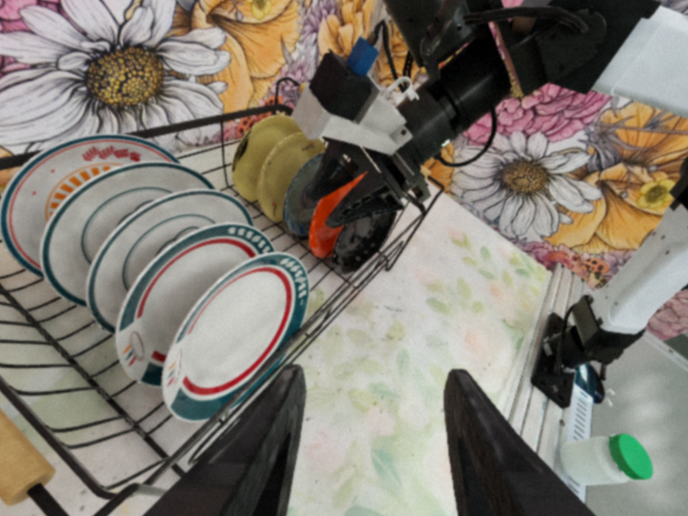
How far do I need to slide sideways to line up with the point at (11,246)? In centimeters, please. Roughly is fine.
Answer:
Probably 33 cm to the left.
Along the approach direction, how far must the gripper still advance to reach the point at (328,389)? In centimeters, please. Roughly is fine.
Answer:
16 cm forward.
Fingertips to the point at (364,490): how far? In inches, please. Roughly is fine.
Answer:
About 12 in.
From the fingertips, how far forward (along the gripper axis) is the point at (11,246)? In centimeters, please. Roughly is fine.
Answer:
Something like 16 cm.
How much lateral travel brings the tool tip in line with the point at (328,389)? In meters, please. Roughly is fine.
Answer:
0.06 m to the left to line up with the point at (328,389).
